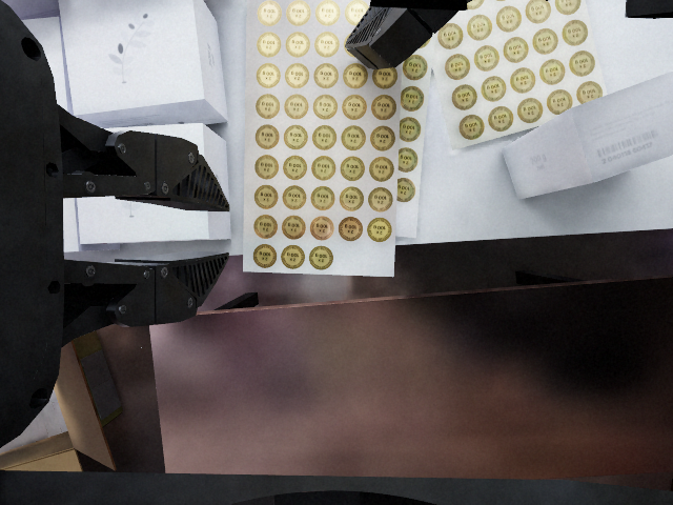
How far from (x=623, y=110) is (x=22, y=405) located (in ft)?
0.945

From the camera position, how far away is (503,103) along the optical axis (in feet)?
0.905

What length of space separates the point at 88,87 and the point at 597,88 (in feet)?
1.338

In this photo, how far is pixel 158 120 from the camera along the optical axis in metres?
0.270

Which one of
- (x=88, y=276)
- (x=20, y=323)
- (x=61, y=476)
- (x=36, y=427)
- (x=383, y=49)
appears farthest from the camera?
(x=36, y=427)

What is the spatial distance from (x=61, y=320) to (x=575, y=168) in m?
0.260

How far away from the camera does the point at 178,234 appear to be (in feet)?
0.812

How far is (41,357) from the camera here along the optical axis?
2.58 inches

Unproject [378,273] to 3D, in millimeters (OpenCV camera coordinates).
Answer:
(37, 18, 285)

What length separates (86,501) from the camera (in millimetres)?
14

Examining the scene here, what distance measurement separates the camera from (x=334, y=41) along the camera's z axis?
0.908 feet

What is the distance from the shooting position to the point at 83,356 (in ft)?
3.409

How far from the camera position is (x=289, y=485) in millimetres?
15

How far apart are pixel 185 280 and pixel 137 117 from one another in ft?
0.605

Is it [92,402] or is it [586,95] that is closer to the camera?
[586,95]

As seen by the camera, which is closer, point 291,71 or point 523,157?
point 523,157

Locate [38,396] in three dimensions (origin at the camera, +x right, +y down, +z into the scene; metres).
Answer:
(-0.062, 0.030, 0.067)
